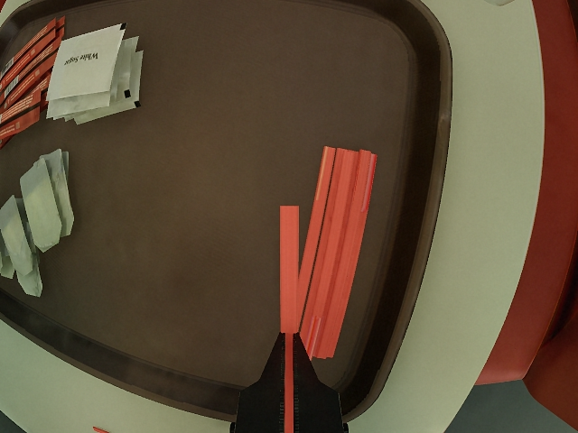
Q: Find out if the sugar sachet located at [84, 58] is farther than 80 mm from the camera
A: Yes
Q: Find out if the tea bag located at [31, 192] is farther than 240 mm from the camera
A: No
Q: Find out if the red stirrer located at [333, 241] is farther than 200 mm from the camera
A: No
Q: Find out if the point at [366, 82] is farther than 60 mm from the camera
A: Yes
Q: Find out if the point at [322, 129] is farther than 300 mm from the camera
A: No
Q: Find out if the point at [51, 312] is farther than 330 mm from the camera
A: No
